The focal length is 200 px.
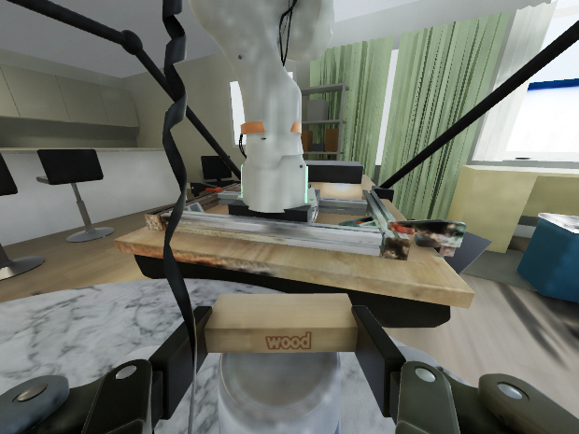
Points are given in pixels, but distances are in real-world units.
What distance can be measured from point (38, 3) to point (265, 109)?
49.2 centimetres

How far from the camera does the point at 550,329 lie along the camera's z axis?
3.675ft

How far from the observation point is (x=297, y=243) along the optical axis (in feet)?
1.229

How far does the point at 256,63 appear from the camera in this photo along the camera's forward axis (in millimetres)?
306

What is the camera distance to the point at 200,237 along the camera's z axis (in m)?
0.413

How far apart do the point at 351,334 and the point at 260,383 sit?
2.03 inches

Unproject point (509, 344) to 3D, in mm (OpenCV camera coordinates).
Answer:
(1153, 673, 1030)

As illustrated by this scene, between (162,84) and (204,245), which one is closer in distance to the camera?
(204,245)

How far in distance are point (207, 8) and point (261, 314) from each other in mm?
380

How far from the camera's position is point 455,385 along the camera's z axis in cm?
5.8

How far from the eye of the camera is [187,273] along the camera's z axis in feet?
1.377

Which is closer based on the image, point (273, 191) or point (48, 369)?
point (48, 369)

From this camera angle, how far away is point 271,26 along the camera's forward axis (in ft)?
0.959

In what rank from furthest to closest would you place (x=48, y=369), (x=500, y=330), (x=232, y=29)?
(x=500, y=330)
(x=232, y=29)
(x=48, y=369)

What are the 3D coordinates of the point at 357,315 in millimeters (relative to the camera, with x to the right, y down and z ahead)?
(32, 46, 92)

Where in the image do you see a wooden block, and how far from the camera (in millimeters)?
[326,318], 96 millimeters

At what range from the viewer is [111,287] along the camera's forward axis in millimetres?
342

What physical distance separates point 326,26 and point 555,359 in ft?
5.644
